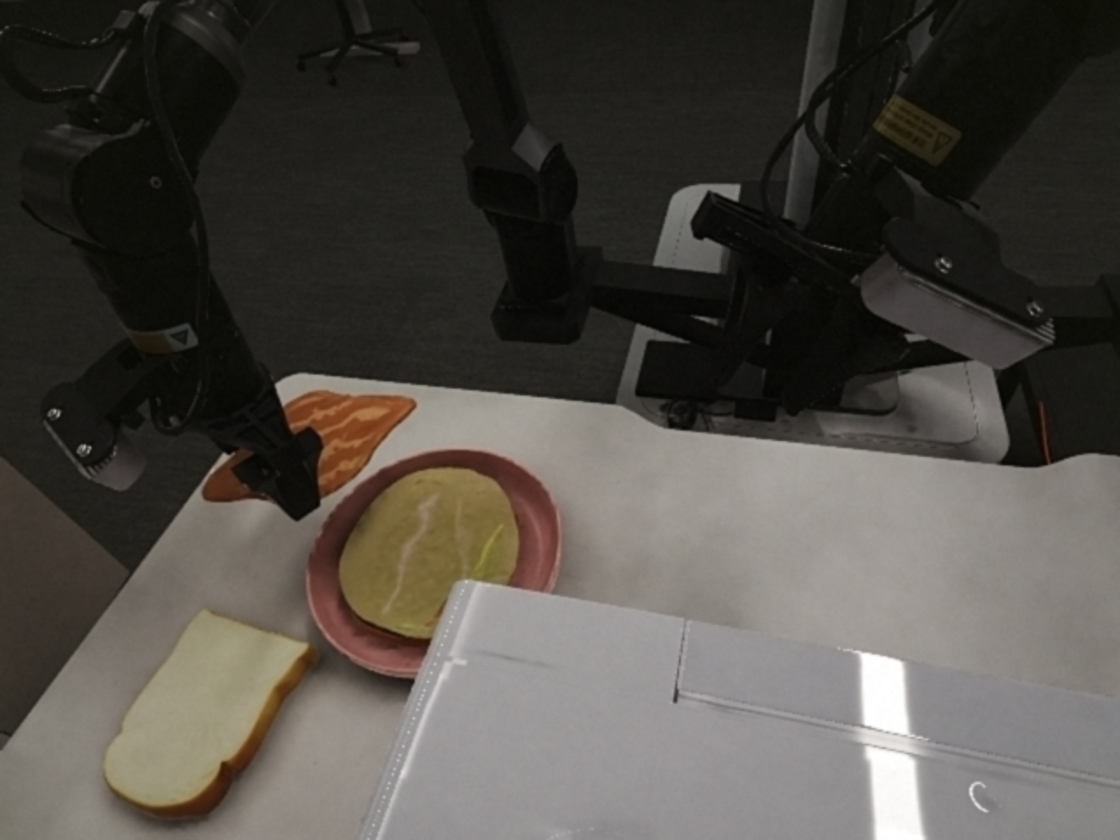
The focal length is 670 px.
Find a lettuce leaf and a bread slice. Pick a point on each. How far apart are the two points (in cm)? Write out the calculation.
Lettuce leaf: at (406, 590), depth: about 53.4 cm
Bread slice: at (240, 688), depth: about 49.8 cm
Offset across the image: about 13.1 cm
Depth offset = 53.4 - 49.8 = 3.6 cm
Total distance = sqrt(offset across the image^2 + depth offset^2) = sqrt(13.1^2 + 3.6^2) = 13.6 cm
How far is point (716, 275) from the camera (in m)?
0.803
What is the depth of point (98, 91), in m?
0.332
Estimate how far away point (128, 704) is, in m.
0.522
